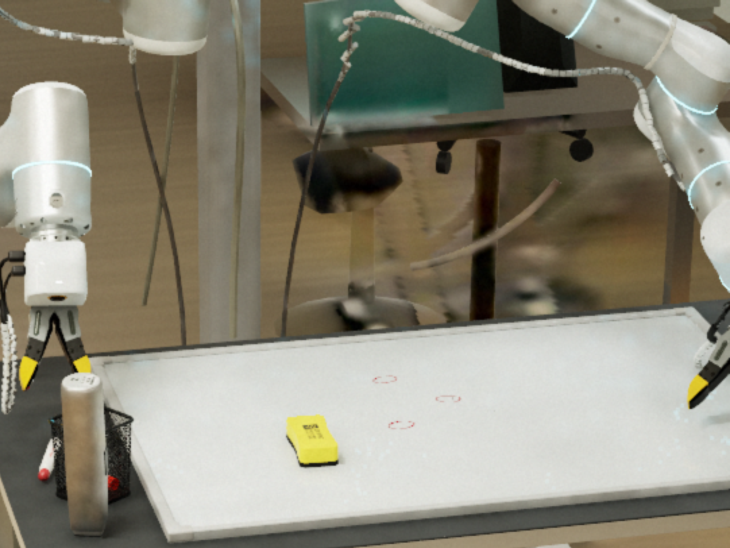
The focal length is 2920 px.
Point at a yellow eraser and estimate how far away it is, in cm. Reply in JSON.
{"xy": [305, 440], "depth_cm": 377.5}
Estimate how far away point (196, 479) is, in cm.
373.1
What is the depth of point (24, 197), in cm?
373.4
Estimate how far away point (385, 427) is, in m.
3.882
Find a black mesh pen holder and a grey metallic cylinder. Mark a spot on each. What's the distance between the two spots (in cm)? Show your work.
Black mesh pen holder: pixel (112, 497), depth ≈ 370.0 cm
Grey metallic cylinder: pixel (81, 509), depth ≈ 357.5 cm
Difference in the image plane ≈ 3.7 cm
Depth difference = 370.0 − 357.5 = 12.5 cm
Distance = √(difference in the image plane² + depth difference²) = √(3.7² + 12.5²) = 13.0 cm
